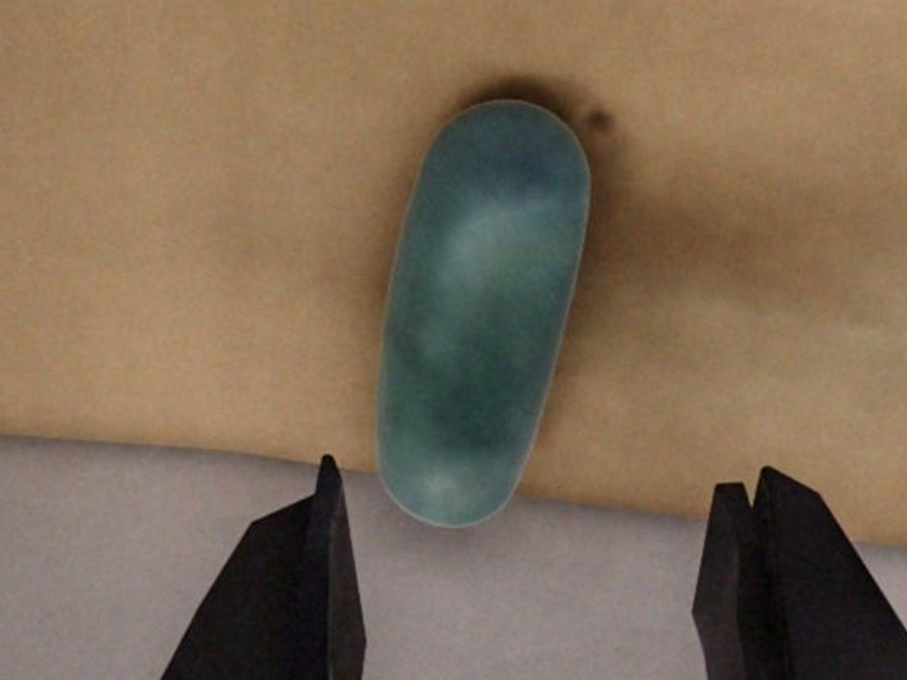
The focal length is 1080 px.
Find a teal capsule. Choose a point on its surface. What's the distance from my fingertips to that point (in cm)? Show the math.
Where the fingertips would meet: at (529, 553), depth: about 11.8 cm
Teal capsule: at (470, 361), depth: about 13.9 cm
Forward = object depth - fingertip depth = 13.9 - 11.8 = 2.1 cm
Right of the fingertips: about -0.7 cm
Down from the fingertips: about -2.2 cm
Total distance = sqrt(forward^2 + right^2 + down^2) = sqrt(2.1^2 + (-0.7)^2 + (-2.2)^2) = 3.1 cm
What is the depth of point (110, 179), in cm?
15.0
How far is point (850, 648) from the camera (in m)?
0.09
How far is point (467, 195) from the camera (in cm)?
12.8
